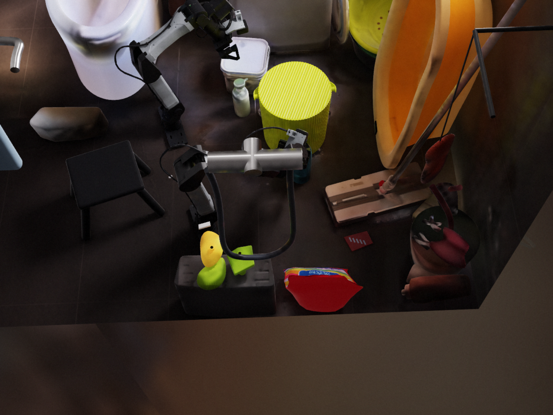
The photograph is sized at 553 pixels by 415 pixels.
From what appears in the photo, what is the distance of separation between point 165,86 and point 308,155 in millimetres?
565

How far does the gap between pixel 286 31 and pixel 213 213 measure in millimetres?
847

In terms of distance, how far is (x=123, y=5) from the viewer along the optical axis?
2798 mm

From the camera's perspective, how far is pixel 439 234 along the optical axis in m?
2.354

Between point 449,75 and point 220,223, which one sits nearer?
point 220,223

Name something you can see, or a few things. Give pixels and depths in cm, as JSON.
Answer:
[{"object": "laundry detergent bag", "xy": [319, 286], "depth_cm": 222.4}, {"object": "brown block", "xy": [76, 128], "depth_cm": 268.8}, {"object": "flat mop", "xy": [376, 187], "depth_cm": 259.6}, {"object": "low stool", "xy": [120, 172], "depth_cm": 244.6}, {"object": "light green bottle", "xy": [244, 110], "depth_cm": 277.3}]

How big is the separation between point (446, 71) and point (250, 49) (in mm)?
885

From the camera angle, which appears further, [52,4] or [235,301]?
[52,4]

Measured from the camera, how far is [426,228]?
236.9 centimetres

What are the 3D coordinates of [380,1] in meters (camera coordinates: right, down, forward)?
(0.411, -0.812, 2.887)

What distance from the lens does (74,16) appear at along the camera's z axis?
2713 mm

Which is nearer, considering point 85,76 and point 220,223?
point 220,223

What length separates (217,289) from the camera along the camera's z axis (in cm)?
220.8

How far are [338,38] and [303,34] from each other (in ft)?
0.596

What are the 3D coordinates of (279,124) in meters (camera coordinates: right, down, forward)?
(0.011, -0.287, 2.517)

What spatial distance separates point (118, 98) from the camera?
285.9cm

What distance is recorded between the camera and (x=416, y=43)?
8.421 ft

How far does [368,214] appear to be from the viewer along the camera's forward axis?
256.4 cm
